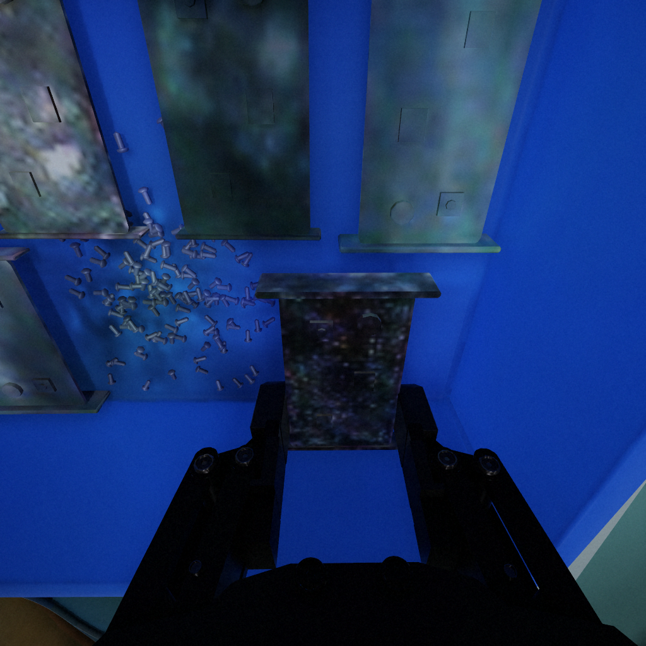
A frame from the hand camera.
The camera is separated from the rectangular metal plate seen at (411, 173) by 0.091m.
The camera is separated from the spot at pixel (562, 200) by 0.081m.
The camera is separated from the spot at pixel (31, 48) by 0.077m.
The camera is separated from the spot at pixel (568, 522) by 0.082m.
